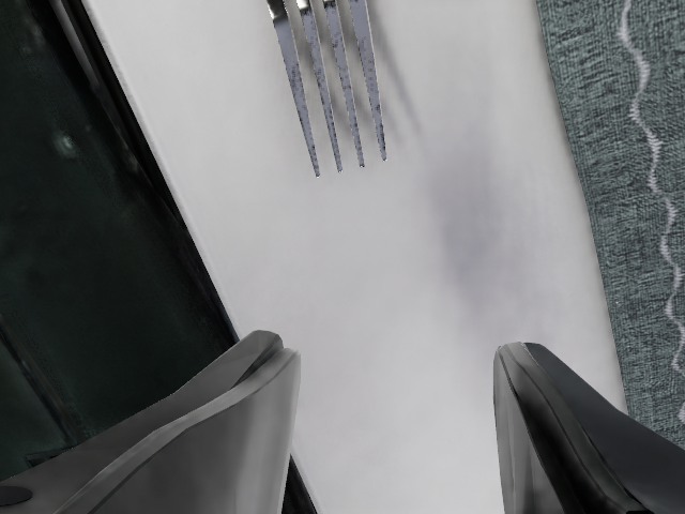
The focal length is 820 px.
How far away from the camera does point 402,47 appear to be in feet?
0.732

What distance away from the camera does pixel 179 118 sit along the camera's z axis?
0.241m

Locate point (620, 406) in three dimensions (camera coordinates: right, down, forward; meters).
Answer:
(0.095, 0.051, 0.281)

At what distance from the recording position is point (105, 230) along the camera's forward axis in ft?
0.865

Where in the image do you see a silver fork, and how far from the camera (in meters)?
(282, 31), 0.218 meters

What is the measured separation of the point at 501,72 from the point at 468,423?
0.128m

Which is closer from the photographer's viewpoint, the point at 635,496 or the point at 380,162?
the point at 635,496

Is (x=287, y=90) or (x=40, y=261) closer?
(x=287, y=90)

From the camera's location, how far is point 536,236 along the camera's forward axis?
249 millimetres

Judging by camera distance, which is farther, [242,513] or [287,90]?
[287,90]

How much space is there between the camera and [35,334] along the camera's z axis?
289mm

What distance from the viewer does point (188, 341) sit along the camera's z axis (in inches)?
11.19

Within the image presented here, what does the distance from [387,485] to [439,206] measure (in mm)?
121

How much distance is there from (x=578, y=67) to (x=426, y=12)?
42 millimetres

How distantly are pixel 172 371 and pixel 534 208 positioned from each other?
0.452 ft

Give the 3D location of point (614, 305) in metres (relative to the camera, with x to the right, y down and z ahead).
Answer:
(0.084, 0.015, 0.255)

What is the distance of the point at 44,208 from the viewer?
0.261m

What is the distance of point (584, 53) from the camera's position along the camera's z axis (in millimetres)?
213
